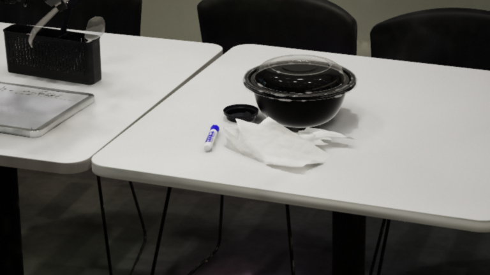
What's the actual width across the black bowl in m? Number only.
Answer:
0.23
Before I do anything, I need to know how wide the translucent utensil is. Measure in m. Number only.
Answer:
0.05
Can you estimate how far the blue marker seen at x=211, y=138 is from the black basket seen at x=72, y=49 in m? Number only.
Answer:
0.56
